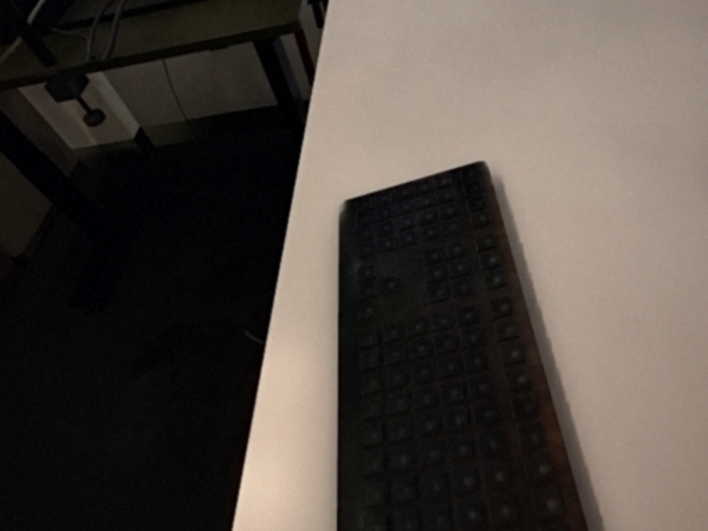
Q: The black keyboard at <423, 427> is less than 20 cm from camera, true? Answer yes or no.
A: no
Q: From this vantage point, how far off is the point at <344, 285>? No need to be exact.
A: About 42 cm.
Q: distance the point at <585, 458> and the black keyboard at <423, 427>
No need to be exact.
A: Roughly 11 cm in a straight line.
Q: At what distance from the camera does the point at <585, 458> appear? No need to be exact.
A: About 31 cm.
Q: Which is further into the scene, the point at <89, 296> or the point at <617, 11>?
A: The point at <89, 296> is deeper.
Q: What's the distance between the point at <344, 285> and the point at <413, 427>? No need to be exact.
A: About 14 cm, straight-line.
